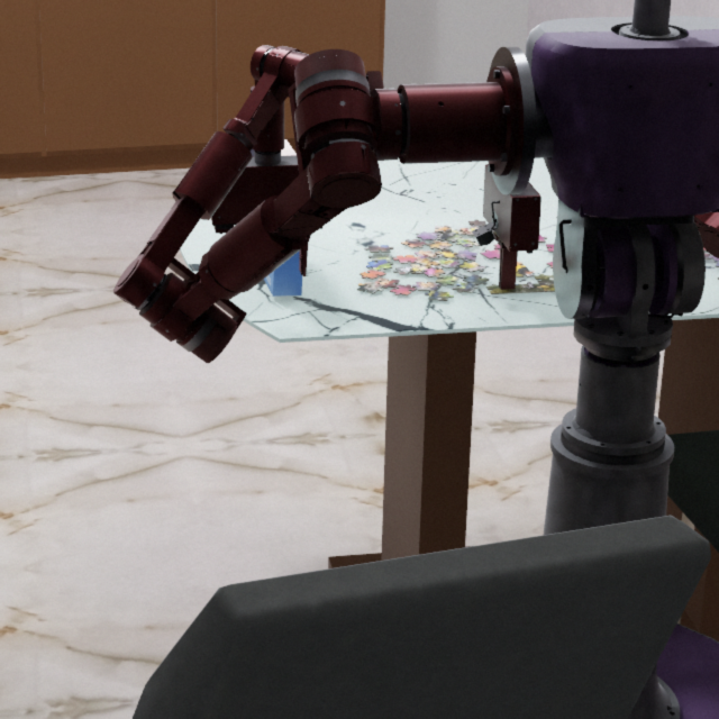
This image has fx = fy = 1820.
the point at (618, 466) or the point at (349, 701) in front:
The point at (349, 701).
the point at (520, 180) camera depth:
2.13 m.
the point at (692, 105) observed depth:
2.11 m.
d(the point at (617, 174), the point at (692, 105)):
0.12 m.
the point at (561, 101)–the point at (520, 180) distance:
0.10 m.
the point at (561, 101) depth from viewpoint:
2.10 m.
